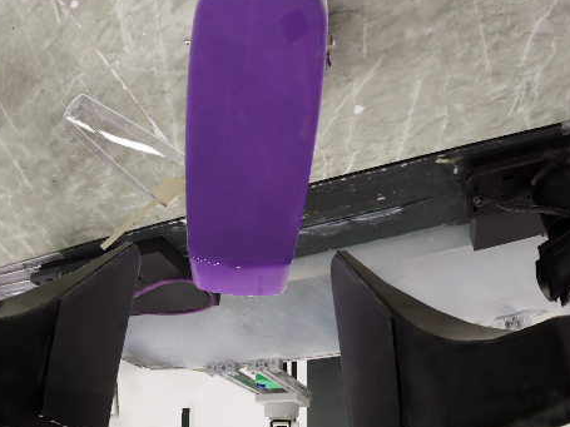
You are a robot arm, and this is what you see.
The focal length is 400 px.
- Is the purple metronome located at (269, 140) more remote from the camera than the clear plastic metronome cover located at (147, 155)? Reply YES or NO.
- NO.
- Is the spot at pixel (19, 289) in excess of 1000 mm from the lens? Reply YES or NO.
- NO.
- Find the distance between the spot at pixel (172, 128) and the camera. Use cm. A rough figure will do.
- 34 cm.
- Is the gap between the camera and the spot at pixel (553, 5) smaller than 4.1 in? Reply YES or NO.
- NO.
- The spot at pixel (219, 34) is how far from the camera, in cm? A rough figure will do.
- 19 cm.
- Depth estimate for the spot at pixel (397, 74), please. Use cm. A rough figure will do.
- 30 cm.
